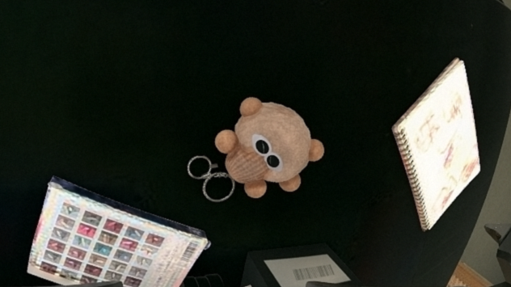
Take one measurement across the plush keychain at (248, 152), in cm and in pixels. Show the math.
Actual span ≈ 7.5 cm
Edge pixels: (223, 130), (292, 191)
Apparent span = √((292 - 223)² + (191 - 130)²) = 92 px
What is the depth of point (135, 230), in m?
0.262
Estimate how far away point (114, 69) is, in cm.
22.9
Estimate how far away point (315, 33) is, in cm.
26.1
